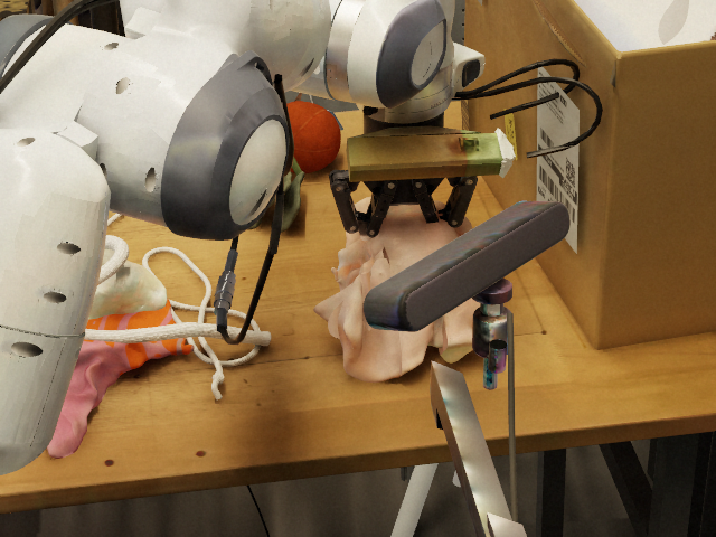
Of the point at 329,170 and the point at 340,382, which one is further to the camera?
the point at 329,170

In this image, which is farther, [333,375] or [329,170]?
[329,170]

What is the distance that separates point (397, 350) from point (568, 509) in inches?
47.55

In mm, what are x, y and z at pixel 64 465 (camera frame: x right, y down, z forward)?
(-257, 173, 1497)

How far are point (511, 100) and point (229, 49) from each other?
68.9 cm

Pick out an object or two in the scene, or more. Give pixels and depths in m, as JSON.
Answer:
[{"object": "thin white rope", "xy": [194, 266], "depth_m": 1.731}, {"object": "thick white rope", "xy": [167, 332], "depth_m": 1.574}]

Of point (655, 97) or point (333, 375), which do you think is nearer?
point (655, 97)

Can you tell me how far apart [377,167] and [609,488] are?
4.561 ft

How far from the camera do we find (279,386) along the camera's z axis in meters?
1.58

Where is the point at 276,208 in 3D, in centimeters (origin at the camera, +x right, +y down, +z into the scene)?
(-5.5, -4.1, 116.0)

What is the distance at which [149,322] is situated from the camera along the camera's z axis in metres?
1.62

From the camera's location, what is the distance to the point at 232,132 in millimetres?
1020

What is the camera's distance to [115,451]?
1512 mm

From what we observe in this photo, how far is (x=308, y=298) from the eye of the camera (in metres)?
1.70

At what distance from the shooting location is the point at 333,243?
5.819 feet

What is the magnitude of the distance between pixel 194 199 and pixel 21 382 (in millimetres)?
149

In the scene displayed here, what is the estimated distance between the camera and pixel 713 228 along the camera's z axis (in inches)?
61.87

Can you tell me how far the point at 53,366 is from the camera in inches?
39.32
